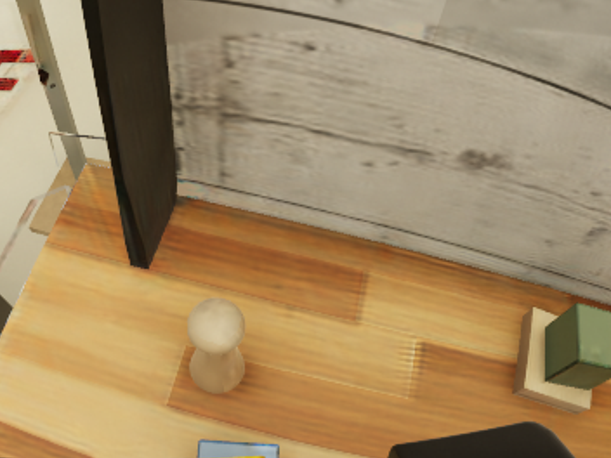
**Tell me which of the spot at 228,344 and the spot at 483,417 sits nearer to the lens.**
the spot at 228,344

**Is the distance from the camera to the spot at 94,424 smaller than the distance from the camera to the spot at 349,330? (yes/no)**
yes

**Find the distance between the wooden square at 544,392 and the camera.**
about 21.6 centimetres

